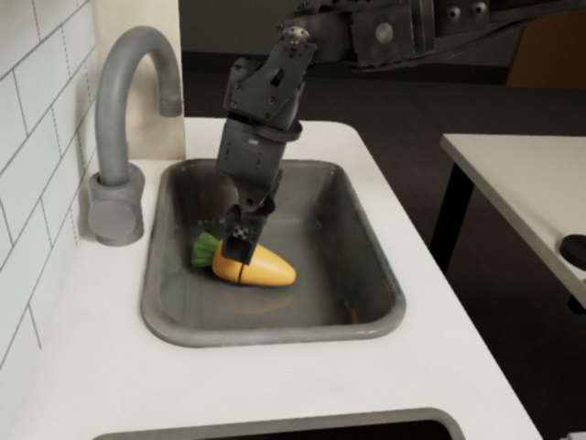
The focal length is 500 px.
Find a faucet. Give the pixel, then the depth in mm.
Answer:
(114, 225), 360 mm

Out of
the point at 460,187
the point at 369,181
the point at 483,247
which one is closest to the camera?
the point at 369,181

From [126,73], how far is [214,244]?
0.157 metres

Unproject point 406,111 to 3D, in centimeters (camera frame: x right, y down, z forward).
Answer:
(51.9, -49.4, 227.0)

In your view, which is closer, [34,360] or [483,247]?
[34,360]

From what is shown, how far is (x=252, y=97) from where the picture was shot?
33.1cm

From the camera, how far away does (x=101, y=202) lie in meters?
0.348

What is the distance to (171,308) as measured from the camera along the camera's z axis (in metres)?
0.362

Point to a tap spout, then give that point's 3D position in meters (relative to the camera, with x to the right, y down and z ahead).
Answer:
(108, 97), at (-0.121, -0.080, 0.328)

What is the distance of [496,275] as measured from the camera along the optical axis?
4.272 ft

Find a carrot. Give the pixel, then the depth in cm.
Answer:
(263, 271), 42.1 cm

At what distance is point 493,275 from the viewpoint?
51.22 inches

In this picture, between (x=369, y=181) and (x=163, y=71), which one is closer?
(x=163, y=71)

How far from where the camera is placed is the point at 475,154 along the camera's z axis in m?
0.878

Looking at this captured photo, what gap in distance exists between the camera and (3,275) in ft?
0.779

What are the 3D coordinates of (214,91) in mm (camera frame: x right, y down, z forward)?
(-357, -587, 2275)

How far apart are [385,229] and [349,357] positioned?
0.493 ft

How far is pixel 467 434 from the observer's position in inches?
10.50

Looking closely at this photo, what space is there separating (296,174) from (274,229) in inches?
2.39

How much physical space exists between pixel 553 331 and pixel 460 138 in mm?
541
